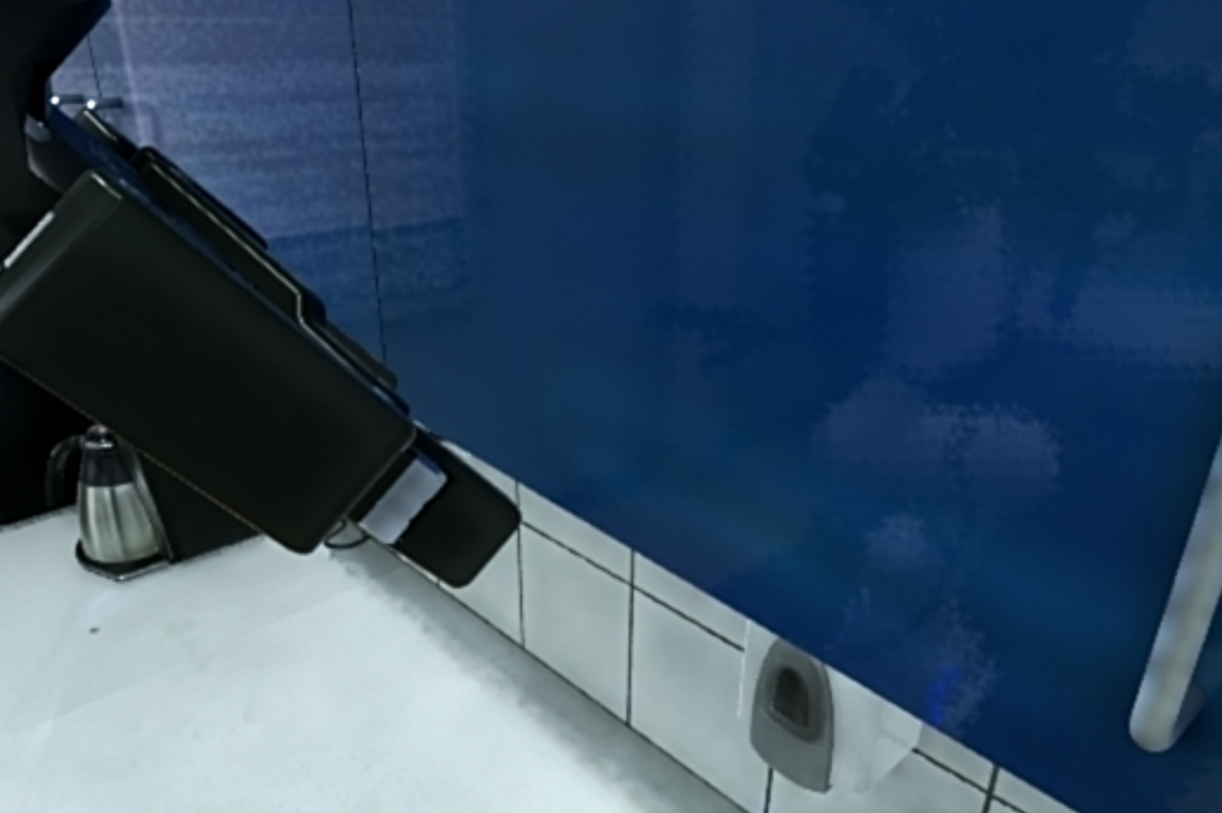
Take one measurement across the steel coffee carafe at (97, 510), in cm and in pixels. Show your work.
Actual span ≈ 21.1 cm
Endpoints: (68, 437), (118, 562)
Span in the image = √((118 − 68)² + (562 − 437)²) = 135 px
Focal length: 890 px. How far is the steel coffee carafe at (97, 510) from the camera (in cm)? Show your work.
Depth = focal length × actual span / span in the image = 890 × 21.1 / 135 = 139.1 cm
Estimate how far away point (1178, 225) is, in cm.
19.3
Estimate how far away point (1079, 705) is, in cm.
24.0
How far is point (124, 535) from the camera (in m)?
1.38
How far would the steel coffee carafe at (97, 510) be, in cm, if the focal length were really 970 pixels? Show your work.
Depth = focal length × actual span / span in the image = 970 × 21.1 / 135 = 151.6 cm
